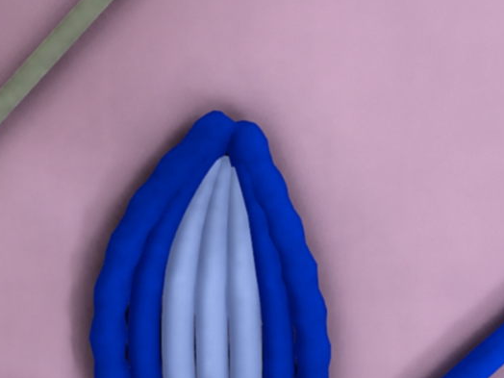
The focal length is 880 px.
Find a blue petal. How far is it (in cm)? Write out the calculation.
Location: (236, 206)
Opposite edges: (89, 334), (326, 309)
Size in the image = sqrt((326 - 89)**2 + (334 - 309)**2) = 238 px
Physical size ~ 3.8 cm
Distance from the camera = focal length * physical size / size in the image = 880 * 3.8 / 238 = 14.1 cm
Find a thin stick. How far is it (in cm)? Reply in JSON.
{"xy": [96, 2], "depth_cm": 13.1}
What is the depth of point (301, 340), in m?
0.14
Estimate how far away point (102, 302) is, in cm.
13.9
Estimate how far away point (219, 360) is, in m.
0.14
